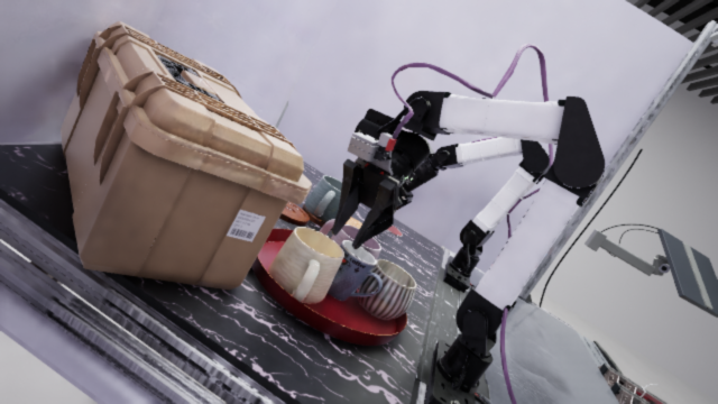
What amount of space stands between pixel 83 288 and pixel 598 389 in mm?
1117

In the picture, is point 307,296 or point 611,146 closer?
point 307,296

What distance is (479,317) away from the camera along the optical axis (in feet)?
2.218

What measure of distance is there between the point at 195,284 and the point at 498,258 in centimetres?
43.2

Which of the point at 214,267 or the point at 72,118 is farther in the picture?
the point at 72,118

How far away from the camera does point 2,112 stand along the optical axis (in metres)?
0.703

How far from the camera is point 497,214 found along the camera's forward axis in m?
1.261

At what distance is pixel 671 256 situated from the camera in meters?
1.371

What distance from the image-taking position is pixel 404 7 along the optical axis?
151.8 centimetres

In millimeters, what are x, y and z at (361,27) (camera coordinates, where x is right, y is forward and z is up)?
(9, 1571, 590)

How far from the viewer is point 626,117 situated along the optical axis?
1.444 m

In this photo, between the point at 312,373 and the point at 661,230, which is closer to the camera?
the point at 312,373

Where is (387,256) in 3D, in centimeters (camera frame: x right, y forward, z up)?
(7.2, 117.6, -13.8)

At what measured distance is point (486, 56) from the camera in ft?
4.828

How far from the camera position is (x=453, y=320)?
3.374ft

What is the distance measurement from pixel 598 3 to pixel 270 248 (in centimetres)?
122.9

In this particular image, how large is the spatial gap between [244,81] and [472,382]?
3.340ft

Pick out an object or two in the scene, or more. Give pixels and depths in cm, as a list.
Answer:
- cream cup [296, 271]: 70.6 cm
- grey white ribbed cup [394, 295]: 79.0 cm
- tan toolbox [186, 162]: 49.7 cm
